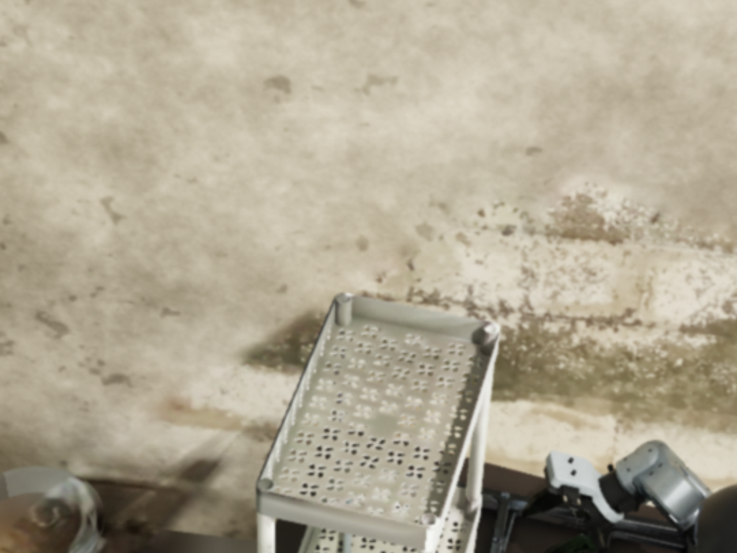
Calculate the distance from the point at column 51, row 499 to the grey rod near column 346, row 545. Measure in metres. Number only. 1.3
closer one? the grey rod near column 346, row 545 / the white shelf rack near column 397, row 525 white shelf rack
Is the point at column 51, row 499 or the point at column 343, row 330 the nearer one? point at column 343, row 330
